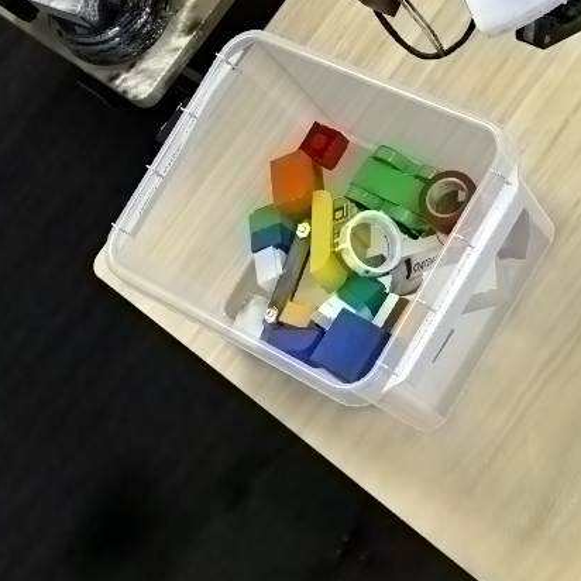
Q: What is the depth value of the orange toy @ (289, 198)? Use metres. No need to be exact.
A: 1.5
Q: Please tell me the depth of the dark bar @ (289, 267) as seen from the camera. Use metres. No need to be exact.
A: 1.5
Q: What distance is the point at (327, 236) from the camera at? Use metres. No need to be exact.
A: 1.5
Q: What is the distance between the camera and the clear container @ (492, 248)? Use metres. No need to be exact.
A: 1.3
